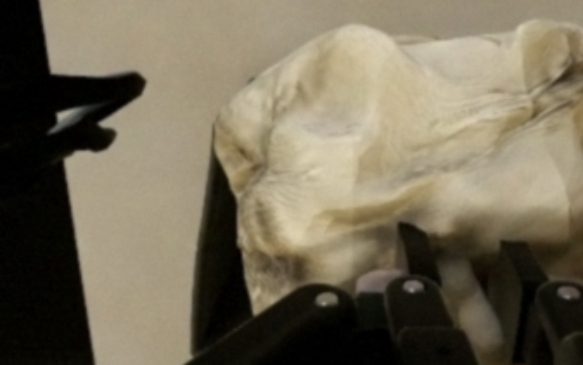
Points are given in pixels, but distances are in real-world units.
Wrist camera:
[INFO] point (x=35, y=52) ↔ point (x=113, y=208) distance: 92 cm
[INFO] viewer distance to point (x=561, y=326): 11 cm
[INFO] point (x=339, y=225) → point (x=388, y=175) length: 2 cm
[INFO] point (x=35, y=52) observed depth: 127 cm
